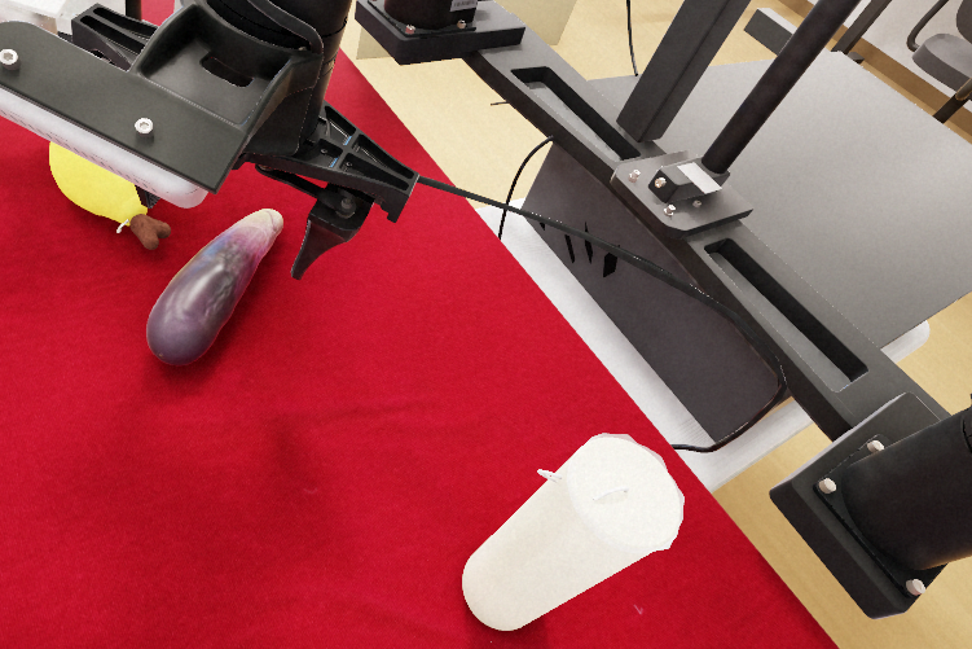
Query: What distance is the eggplant from the camera at?
Result: 38.1 centimetres
Query: How much jaw opening does the eggplant require?
Result: 4.0 centimetres
Query: Width of the white candle please.
Result: 4.9 centimetres
